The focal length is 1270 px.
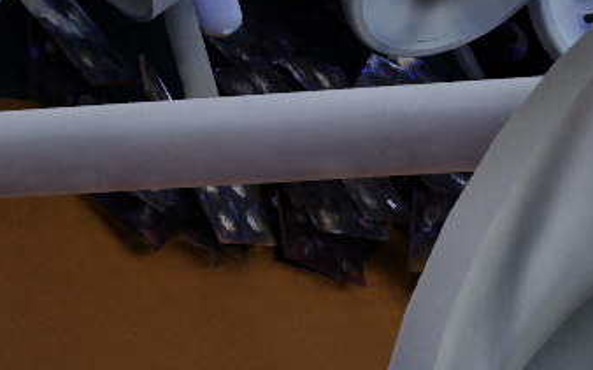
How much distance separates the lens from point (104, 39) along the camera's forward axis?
1.352 feet

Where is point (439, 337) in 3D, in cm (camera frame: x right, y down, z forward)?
(0.7, 0.8, 6.4)

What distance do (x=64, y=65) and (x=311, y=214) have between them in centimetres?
9.3

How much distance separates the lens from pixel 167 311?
1.203ft

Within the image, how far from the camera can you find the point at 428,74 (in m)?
0.551

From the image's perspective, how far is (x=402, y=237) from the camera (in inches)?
18.80

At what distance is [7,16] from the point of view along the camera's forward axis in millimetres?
398

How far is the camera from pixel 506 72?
593mm

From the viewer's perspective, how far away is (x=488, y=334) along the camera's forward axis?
8.3cm

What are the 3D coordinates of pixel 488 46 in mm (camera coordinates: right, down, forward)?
(89, -64, 589)

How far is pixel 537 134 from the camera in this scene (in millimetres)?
69

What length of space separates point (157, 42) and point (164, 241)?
3.85 inches
